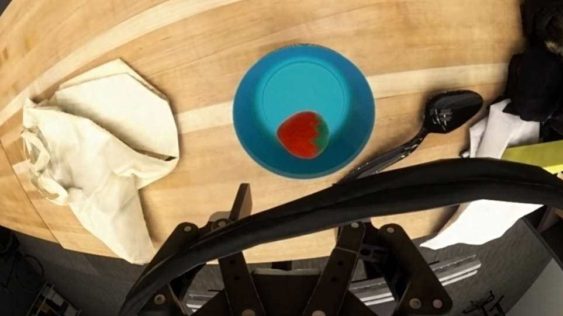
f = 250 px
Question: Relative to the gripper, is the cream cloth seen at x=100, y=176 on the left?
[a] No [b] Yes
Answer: b

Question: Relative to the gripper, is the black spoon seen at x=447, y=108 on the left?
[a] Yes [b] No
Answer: b

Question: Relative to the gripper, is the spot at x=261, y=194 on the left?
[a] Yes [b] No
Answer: a

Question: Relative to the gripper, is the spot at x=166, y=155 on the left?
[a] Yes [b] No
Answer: a

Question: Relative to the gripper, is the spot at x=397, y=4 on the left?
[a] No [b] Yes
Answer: a

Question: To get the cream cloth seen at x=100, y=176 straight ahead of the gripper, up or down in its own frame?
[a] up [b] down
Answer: b

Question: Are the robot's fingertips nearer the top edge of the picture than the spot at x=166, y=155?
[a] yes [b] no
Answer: b

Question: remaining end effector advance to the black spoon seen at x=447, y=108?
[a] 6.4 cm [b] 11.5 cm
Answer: b

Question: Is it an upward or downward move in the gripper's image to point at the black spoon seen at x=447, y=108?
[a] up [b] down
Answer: a

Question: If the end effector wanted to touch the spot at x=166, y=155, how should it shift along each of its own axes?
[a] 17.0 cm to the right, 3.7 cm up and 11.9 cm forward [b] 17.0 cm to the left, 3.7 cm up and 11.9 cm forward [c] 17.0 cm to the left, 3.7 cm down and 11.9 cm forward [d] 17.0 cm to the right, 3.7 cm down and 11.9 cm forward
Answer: c

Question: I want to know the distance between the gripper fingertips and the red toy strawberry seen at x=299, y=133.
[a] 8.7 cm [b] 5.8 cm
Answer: b

